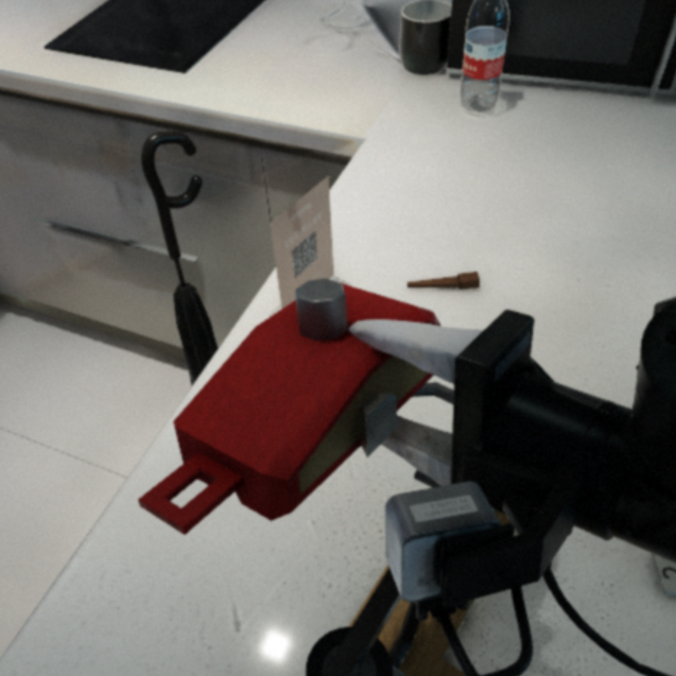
Operator: Which has more distance from the camera: the black umbrella seen at [198, 347] or the black cup seen at [413, 48]? Answer in JSON.
Robot: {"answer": "black umbrella"}
Operator: how far the black cup seen at [413, 48] from the black umbrella seen at [198, 347]
In centimeters, please. Answer in JSON.
Robot: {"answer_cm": 72.2}
Operator: Estimate the camera's range to the clear water bottle seen at [486, 49]. In centimeters, please. Answer in JSON.
Robot: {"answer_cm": 110.6}
Operator: How far is point [659, 452] away from the clear water bottle seen at [486, 49]? In centimeters, please. Answer in JSON.
Robot: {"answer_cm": 98.0}
Operator: camera to point [464, 262] longer than camera to point [215, 611]? Answer in JSON.
Robot: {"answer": true}
Operator: what is distance of point [408, 629] to the camera
In centimeters, please. Answer in JSON.
Robot: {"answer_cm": 56.8}
Operator: From this vantage point, how far off is point [556, 617]? In centimeters, please. Answer in JSON.
Robot: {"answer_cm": 62.3}
Operator: how far point [464, 262] from point [408, 629]
In centimeters, please. Answer in JSON.
Robot: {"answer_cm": 51.2}
